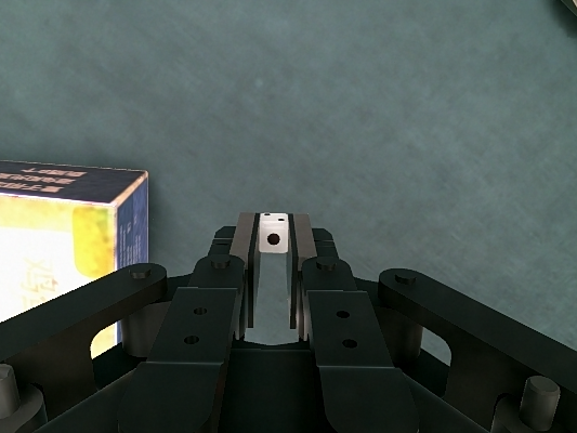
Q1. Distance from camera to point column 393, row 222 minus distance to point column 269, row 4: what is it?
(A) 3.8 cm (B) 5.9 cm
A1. A

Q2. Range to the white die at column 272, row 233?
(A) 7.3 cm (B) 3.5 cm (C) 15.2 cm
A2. C

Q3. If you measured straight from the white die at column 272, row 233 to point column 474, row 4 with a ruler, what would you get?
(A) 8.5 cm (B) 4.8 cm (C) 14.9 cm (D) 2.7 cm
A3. C

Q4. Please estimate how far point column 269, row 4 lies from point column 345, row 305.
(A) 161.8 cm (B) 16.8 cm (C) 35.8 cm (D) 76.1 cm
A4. B

